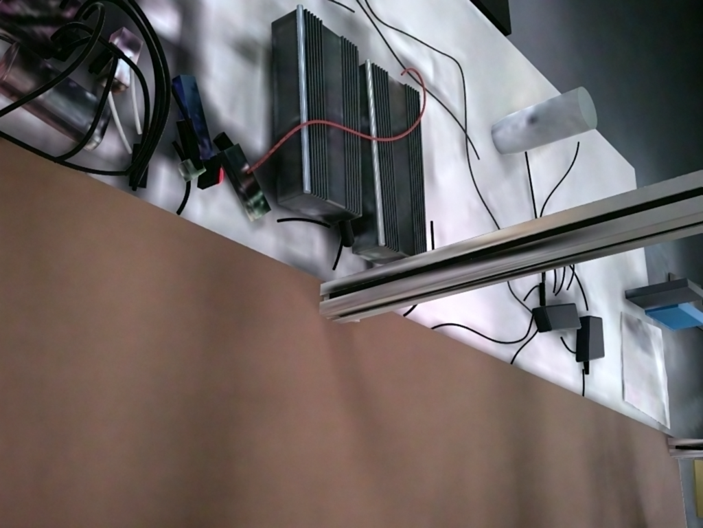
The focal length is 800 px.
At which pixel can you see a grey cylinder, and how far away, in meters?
(508,140), 1.421 meters

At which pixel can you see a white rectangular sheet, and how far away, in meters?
(643,350), 1.766 meters

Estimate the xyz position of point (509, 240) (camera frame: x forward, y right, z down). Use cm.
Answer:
(79.4, 15.7, -2.3)

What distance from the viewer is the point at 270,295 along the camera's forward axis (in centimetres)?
88.7

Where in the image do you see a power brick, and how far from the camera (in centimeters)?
(566, 313), 146.2 centimeters

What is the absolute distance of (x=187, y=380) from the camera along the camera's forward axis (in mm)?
771

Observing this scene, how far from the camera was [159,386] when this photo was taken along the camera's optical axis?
0.744m

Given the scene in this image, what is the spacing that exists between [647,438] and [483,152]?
747mm

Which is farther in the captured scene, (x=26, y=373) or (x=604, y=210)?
(x=604, y=210)

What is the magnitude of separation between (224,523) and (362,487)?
0.217 m

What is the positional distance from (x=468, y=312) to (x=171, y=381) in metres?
0.597

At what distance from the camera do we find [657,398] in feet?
5.859

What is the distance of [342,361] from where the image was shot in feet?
3.151

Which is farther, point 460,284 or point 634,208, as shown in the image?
point 460,284

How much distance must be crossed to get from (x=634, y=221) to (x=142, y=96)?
49.4cm

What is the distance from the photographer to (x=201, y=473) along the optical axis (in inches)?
29.88

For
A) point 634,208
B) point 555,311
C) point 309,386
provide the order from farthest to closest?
point 555,311 > point 309,386 > point 634,208

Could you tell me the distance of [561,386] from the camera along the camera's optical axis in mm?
1440

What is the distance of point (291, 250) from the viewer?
37.19 inches

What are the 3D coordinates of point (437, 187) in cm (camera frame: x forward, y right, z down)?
(125.0, 13.4, -11.9)
